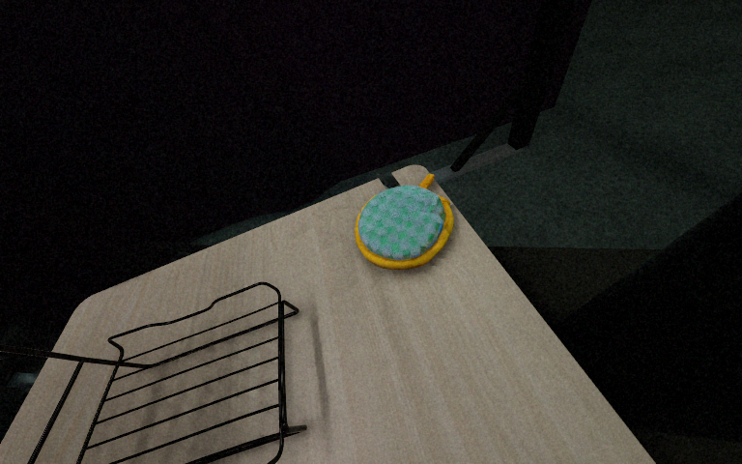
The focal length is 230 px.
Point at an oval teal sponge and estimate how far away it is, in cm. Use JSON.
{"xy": [402, 243], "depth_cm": 25.4}
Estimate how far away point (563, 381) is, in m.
0.179
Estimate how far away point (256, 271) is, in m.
0.322
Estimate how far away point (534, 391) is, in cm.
17.9
